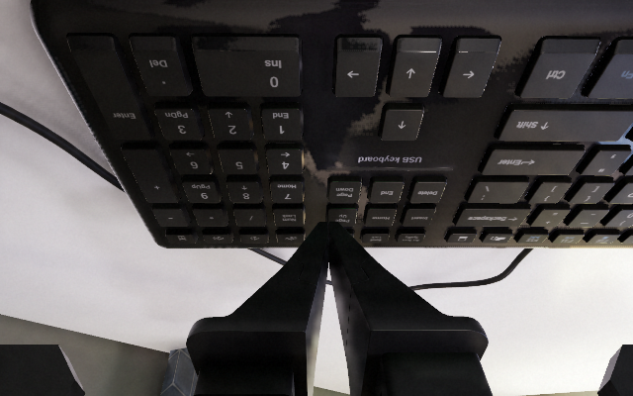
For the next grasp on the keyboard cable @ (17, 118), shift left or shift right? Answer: To reach the keyboard cable @ (17, 118), the hand has to go left.
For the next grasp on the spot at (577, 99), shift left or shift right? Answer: To reach the spot at (577, 99), the hand has to go right.
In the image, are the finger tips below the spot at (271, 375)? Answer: No.
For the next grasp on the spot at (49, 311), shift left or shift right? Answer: To reach the spot at (49, 311), the hand has to go left.
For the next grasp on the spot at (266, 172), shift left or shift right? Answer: To reach the spot at (266, 172), the hand has to go left.
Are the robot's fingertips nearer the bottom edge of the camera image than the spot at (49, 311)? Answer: No.
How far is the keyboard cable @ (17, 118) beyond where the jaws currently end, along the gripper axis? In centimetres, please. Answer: The axial distance from the jaws to the keyboard cable @ (17, 118) is 0.9 cm.
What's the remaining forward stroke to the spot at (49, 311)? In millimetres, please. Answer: Measured along the approach axis, the fingertips are short of the spot at (49, 311) by 111 mm.
